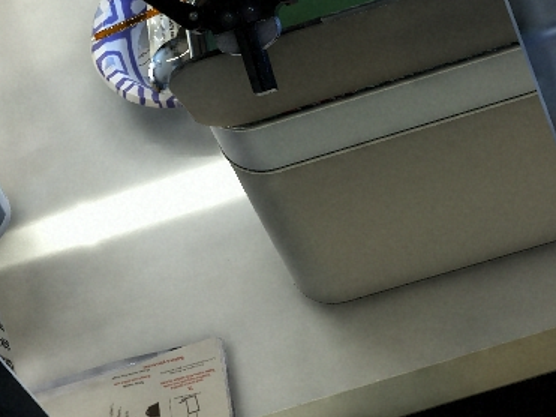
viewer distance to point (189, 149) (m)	1.67
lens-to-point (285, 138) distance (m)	1.41
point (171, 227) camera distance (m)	1.64
